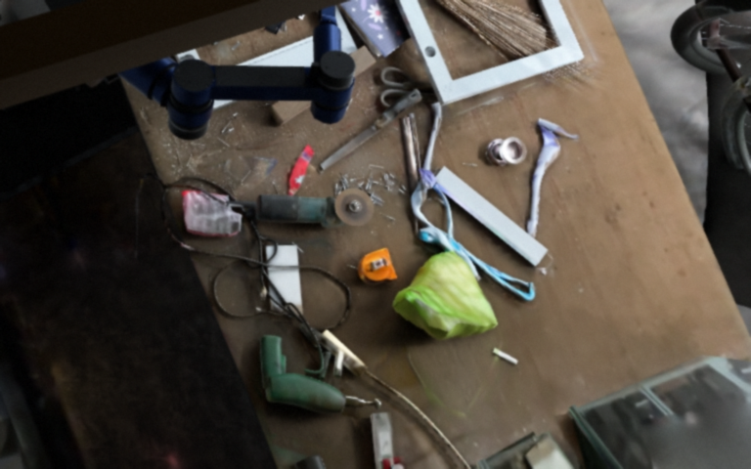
What depth would a depth sensor at the camera report for the white offcut at (498,219)?
Answer: ~4.60 meters
What's the actual width across the green plastic bag at (452,297)?
Answer: ~0.20 meters
Tell me the distance between the camera and the green plastic bag at (452,297).
Answer: ~4.47 meters
